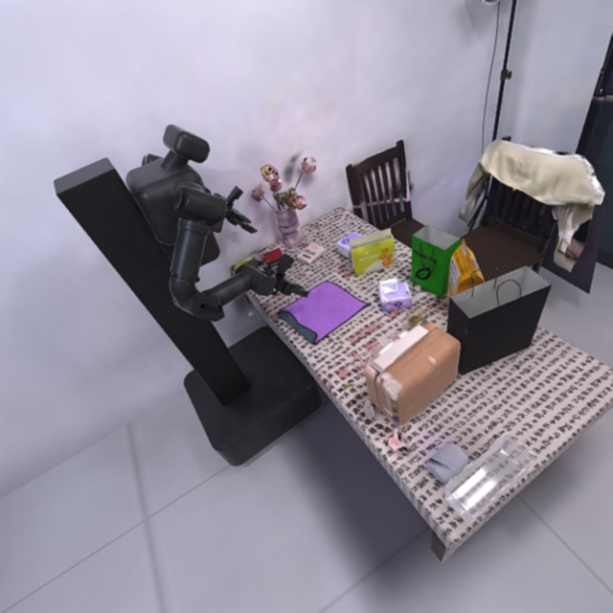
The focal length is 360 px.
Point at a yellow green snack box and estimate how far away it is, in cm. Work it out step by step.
Pixel: (373, 258)
Edges: (351, 258), (394, 245)
Size in pixels = sqrt((394 - 351)^2 + (258 - 245)^2) = 45 px
True size: about 20.3 cm
Distance = focal length * true size / size in pixels = 360 * 20.3 / 45 = 162.4 cm
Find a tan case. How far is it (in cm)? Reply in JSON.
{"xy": [393, 386], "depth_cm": 104.9}
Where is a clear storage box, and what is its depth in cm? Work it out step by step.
Pixel: (501, 471)
Edges: (453, 508), (522, 444)
Size in pixels = sqrt((522 - 453)^2 + (508 - 444)^2) = 94 px
True size: about 25.8 cm
Distance = focal length * true size / size in pixels = 360 * 25.8 / 94 = 98.8 cm
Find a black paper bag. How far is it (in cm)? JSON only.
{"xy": [516, 295], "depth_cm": 123.2}
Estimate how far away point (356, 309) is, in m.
1.586
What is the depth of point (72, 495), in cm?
209.9
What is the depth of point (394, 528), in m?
1.637
